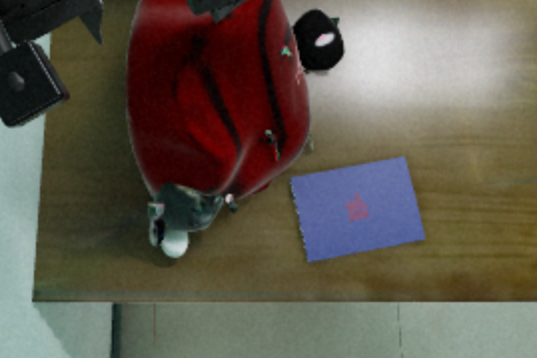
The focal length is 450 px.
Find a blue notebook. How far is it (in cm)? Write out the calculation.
Location: (386, 187)
Opposite edges: (299, 219), (415, 197)
Apparent span = √((415 - 299)² + (219 - 197)²) = 118 px
Physical span ≈ 21.0 cm
Depth = focal length · physical span / apparent span = 450 · 21.0 / 118 = 80.1 cm
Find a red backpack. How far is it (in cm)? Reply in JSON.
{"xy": [186, 103], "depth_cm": 56.0}
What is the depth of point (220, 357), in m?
1.439
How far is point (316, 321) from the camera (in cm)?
146.2
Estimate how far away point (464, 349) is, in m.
1.450
